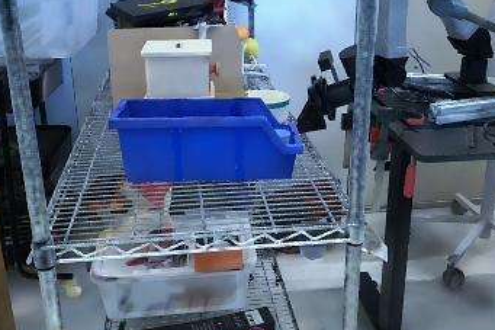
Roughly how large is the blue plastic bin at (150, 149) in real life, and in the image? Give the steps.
Physical size ~ 34.6 cm
Edges: (119, 141), (300, 137)
Size in pixels = sqrt((300 - 119)**2 + (141 - 137)**2) = 181 px
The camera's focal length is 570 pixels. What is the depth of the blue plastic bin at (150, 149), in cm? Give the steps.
Distance = focal length * physical size / size in pixels = 570 * 34.6 / 181 = 109.0 cm
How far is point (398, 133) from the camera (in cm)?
126.4
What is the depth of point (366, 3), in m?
0.825
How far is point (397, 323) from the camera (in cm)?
160.2
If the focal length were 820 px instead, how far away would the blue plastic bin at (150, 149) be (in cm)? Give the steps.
Distance = focal length * physical size / size in pixels = 820 * 34.6 / 181 = 156.8 cm
